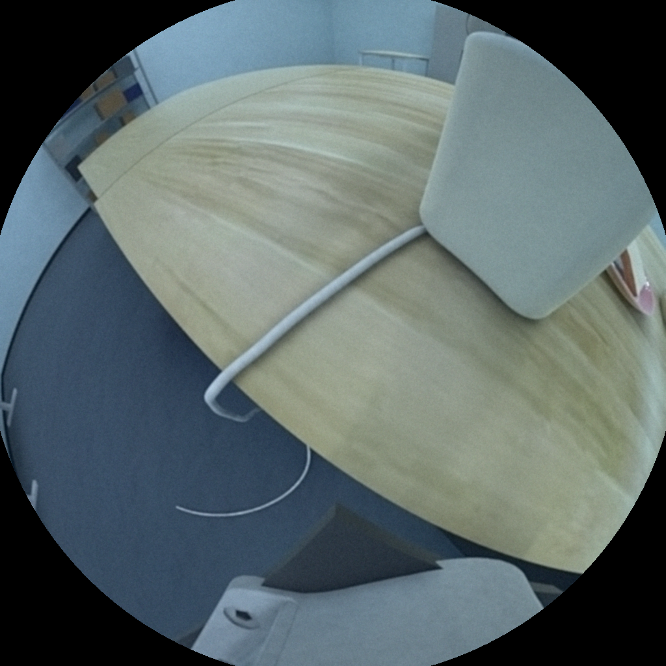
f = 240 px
Check if the toaster cord at (384, 250) is closer to camera than pixel (391, 80). Answer yes or no. Answer: Yes.
Where along the depth axis is pixel (317, 520), counting from the camera? Answer: 0.685 m.
Tell me the distance from the viewpoint to the white toaster at (536, 184). Answer: 0.070 m.
Which one is more distant from the lens: pixel (276, 386) or pixel (191, 383)? Answer: Pixel (191, 383).
Work out whether pixel (187, 109) or pixel (439, 190) is the more distant one. Answer: Pixel (187, 109).
